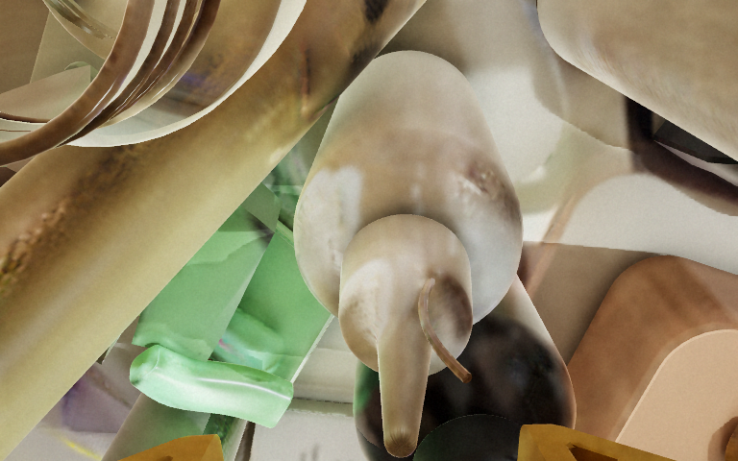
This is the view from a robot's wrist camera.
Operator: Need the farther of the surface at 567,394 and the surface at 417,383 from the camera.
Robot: the surface at 567,394
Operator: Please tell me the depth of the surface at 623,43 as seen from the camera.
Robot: 113 millimeters
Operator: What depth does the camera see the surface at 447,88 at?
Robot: 162 millimeters
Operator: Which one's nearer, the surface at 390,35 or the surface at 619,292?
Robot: the surface at 390,35
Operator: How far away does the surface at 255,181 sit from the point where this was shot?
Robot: 139 millimeters
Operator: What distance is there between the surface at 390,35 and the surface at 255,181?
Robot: 50 millimeters
